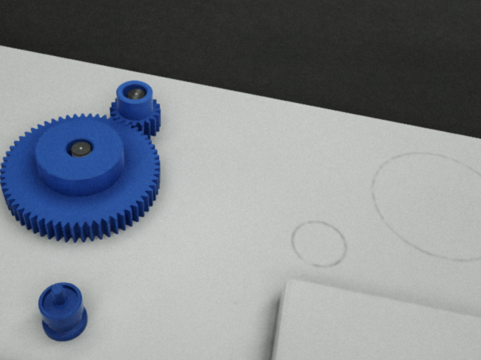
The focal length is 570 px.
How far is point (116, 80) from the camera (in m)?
0.285
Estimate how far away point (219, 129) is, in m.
0.268
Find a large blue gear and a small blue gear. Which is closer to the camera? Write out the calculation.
Large blue gear: pixel (56, 179), depth: about 21.4 cm
Small blue gear: pixel (123, 106), depth: about 24.7 cm
Compare the depths: 21.4 < 24.7
Answer: large blue gear
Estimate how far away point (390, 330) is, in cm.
19.1
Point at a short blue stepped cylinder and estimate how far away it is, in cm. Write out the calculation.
Location: (55, 304)
Edges: (41, 316), (84, 307)
Span in the image = sqrt((84 - 41)^2 + (316 - 307)^2) = 44 px
Real span: about 1.4 cm
Depth = focal length * real span / span in the image = 570 * 1.4 / 44 = 18.1 cm
